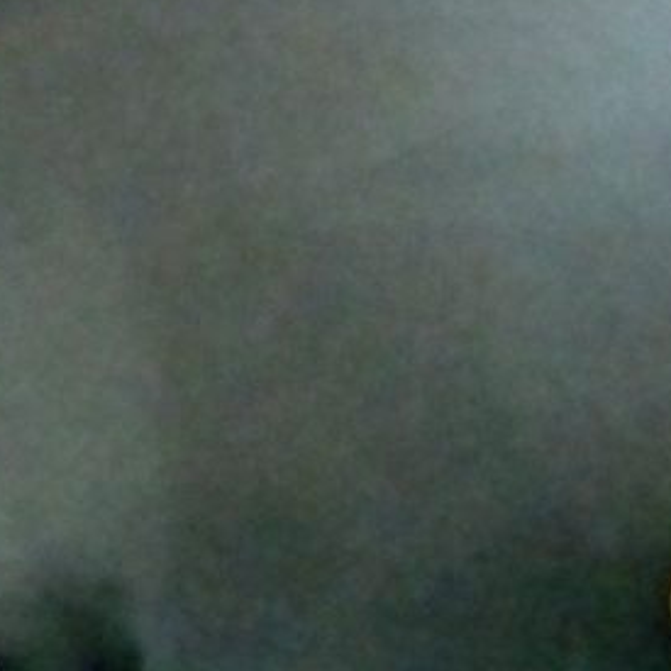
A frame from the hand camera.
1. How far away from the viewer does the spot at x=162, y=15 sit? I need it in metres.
0.205
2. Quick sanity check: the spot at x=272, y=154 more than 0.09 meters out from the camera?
yes
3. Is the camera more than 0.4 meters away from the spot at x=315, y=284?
no
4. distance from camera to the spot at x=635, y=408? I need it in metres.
0.218
